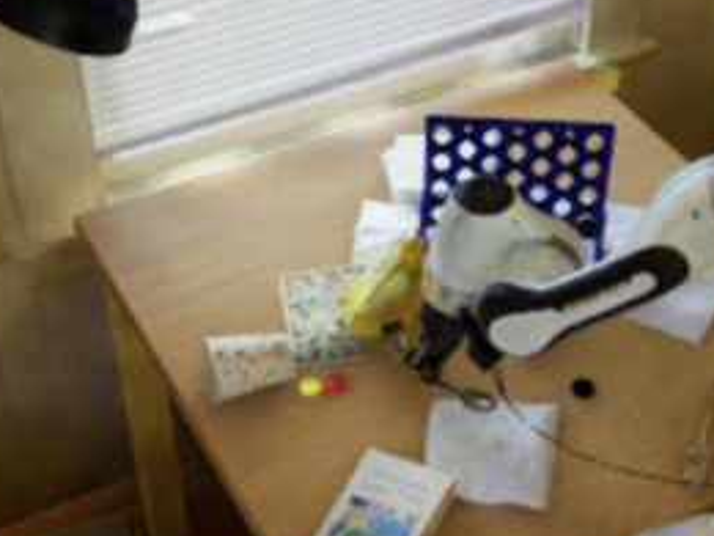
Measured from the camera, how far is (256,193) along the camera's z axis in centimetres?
227.5

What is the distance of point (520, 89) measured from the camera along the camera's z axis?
8.100 ft

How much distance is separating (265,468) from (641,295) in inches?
22.46

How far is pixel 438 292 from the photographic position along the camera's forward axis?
1753 millimetres

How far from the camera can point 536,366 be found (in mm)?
1989

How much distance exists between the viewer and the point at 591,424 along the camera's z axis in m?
1.911

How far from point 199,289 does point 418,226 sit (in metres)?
0.345

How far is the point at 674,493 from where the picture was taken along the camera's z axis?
5.986 ft

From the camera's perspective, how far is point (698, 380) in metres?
1.964

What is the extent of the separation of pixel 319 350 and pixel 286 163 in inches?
16.60

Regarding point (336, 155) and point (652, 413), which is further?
point (336, 155)

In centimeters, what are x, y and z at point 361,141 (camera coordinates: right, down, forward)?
(0.7, -20.6, 236.9)

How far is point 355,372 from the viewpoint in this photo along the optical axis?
6.525ft

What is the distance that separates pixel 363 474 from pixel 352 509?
59mm

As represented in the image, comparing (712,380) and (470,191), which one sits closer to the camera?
(470,191)

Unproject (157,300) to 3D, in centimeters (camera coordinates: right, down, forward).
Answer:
(-28.5, 4.7, 210.0)

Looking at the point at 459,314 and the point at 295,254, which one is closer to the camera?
the point at 459,314
